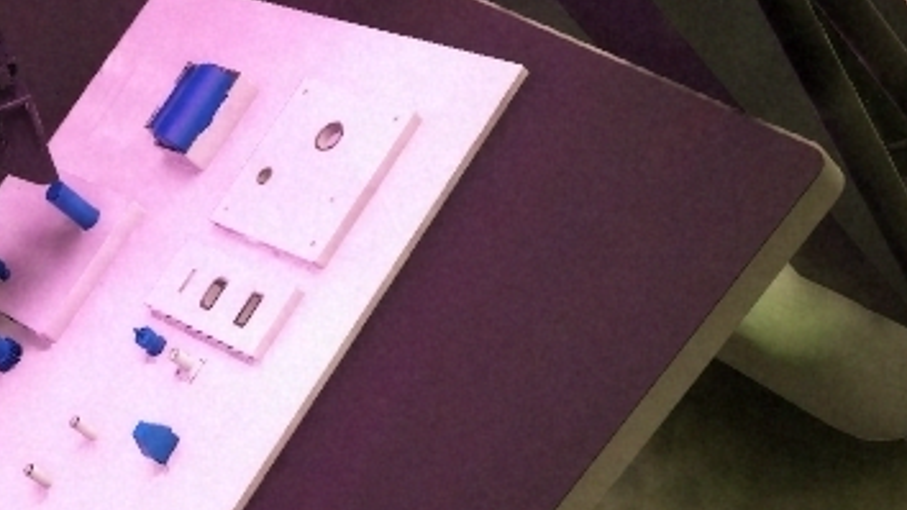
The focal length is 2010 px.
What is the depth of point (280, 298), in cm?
116.3
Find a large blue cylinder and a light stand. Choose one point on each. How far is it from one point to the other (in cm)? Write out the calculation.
Large blue cylinder: pixel (172, 126), depth ≈ 129.0 cm
Light stand: pixel (849, 55), depth ≈ 112.9 cm
Offset across the image ≈ 38.5 cm
Depth offset = 129.0 - 112.9 = 16.1 cm
Distance = sqrt(offset across the image^2 + depth offset^2) = sqrt(38.5^2 + 16.1^2) = 41.7 cm
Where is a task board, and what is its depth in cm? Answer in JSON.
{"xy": [318, 167], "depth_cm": 120.8}
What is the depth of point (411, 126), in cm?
118.1
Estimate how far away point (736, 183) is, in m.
1.010
